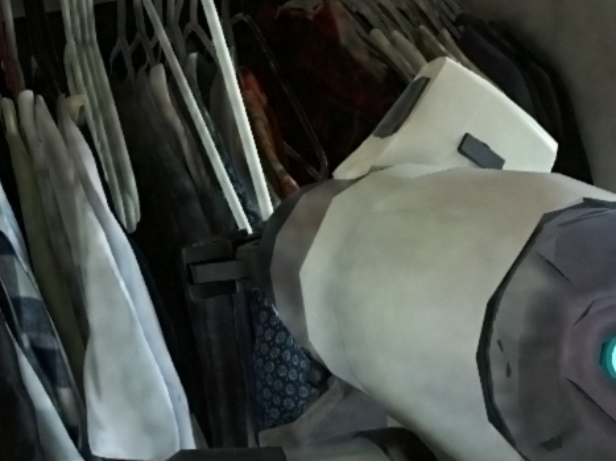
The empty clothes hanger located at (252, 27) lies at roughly 1010 millimeters from the camera.
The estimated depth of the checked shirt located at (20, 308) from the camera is 752 millimeters.
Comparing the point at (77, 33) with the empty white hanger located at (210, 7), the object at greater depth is the point at (77, 33).
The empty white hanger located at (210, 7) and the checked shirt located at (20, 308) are 312 millimeters apart.
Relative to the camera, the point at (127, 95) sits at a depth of 1120 millimeters.
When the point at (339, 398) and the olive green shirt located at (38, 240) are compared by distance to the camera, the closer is the point at (339, 398).
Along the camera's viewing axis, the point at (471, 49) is 1025 millimeters out.
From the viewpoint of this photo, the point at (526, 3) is 1031 millimeters away.
